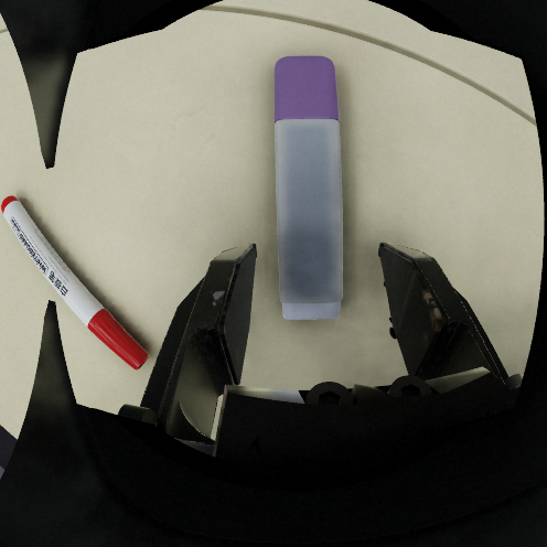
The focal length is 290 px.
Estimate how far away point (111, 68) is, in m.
0.12
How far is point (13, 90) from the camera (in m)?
0.12
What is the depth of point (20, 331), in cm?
13.8
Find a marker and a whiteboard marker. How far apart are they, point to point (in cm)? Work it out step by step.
Marker: at (321, 228), depth ≈ 11.4 cm
Whiteboard marker: at (79, 298), depth ≈ 12.1 cm
Difference in the image plane ≈ 12.6 cm
Depth difference = 12.1 - 11.4 = 0.7 cm
Total distance = √(difference in the image plane² + depth difference²) = √(12.6² + 0.7²) = 12.6 cm
